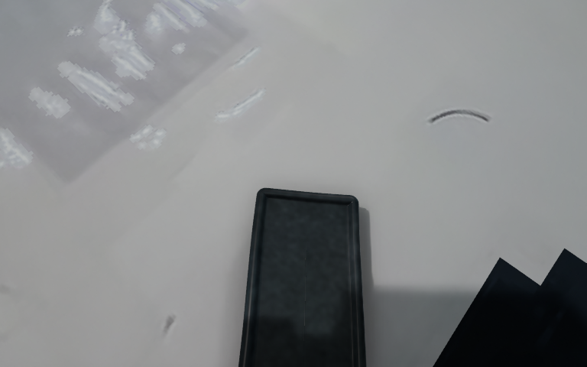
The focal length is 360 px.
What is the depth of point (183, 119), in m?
0.220
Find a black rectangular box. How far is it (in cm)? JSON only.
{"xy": [304, 323], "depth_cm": 15.0}
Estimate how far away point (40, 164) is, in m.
0.208
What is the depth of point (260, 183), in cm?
20.3
